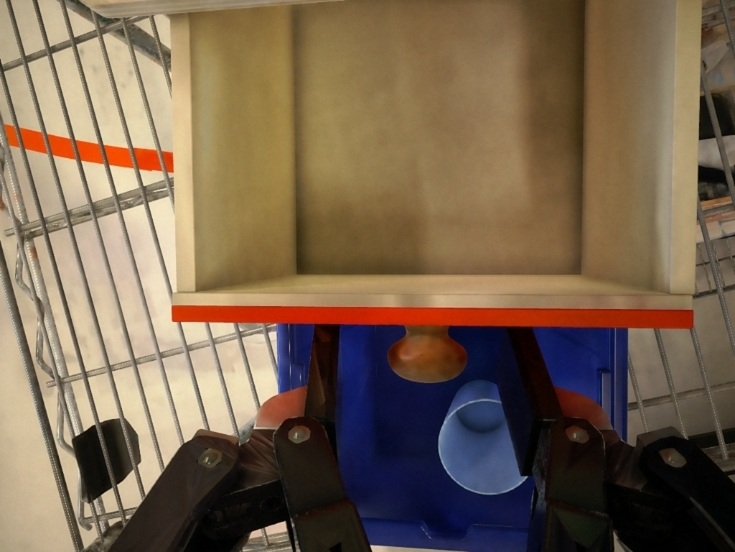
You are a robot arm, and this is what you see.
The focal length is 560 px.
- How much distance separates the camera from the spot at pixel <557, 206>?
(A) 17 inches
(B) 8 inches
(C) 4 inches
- (B) 8 inches
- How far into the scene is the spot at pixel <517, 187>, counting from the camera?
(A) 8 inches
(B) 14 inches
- (A) 8 inches
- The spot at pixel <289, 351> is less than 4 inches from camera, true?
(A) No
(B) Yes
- (A) No
